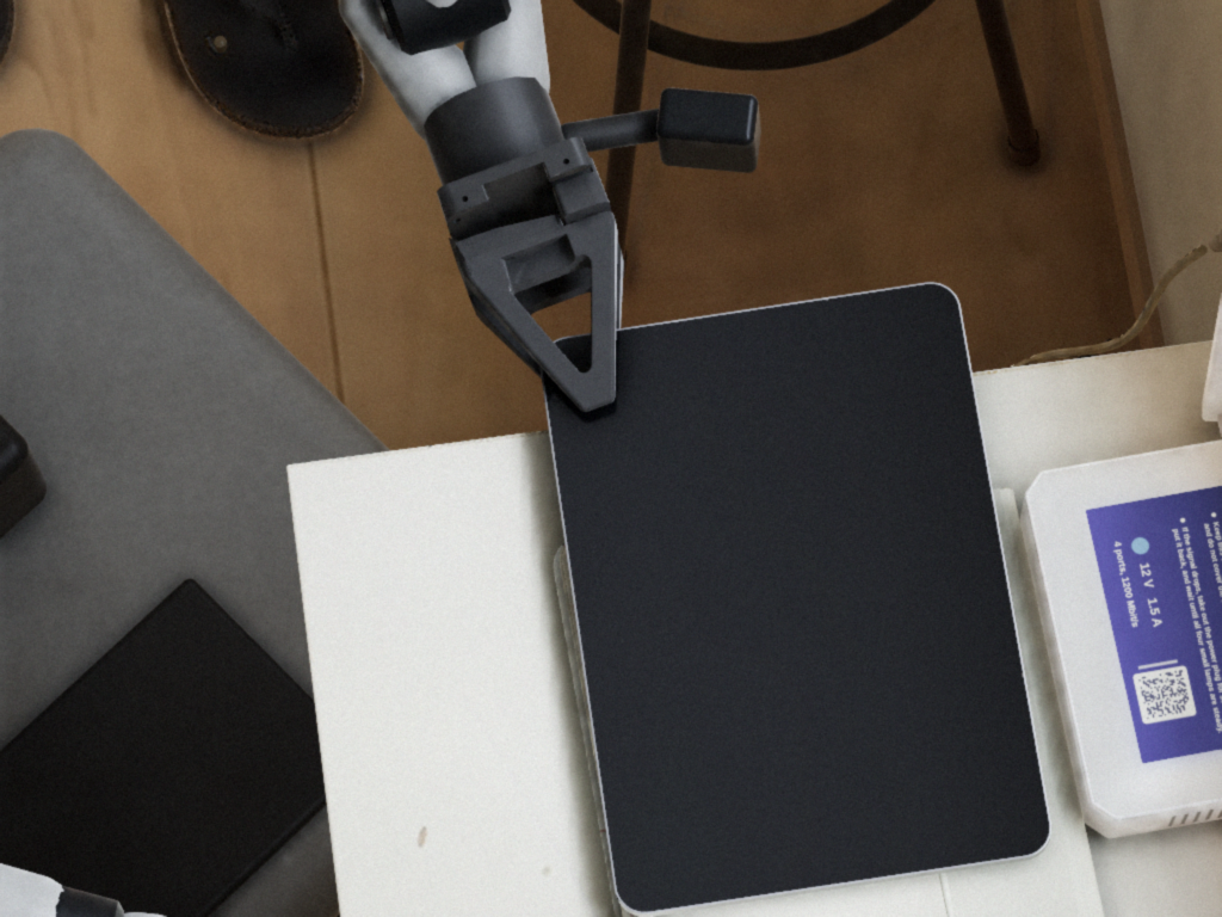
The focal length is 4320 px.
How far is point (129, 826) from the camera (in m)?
2.380
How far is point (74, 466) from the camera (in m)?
2.452
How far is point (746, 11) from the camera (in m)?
2.741
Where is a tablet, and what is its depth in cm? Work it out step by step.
Pixel: (858, 705)
Endpoints: (751, 309), (837, 889)
Apparent size = sqrt((837 - 751)^2 + (889 - 309)^2) = 586 px
Real size: about 25.1 cm
Distance = focal length * real size / apparent size = 4320 * 25.1 / 586 = 185.0 cm
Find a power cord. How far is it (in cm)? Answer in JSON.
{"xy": [1048, 355], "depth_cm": 252.8}
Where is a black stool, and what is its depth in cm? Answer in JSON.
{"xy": [827, 43], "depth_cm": 247.3}
